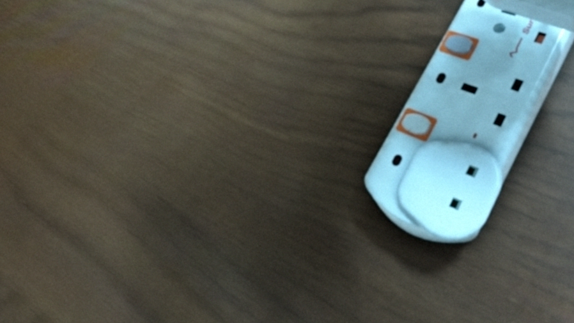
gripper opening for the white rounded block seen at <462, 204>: 4.8 centimeters
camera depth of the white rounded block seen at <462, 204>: 30.3 centimeters
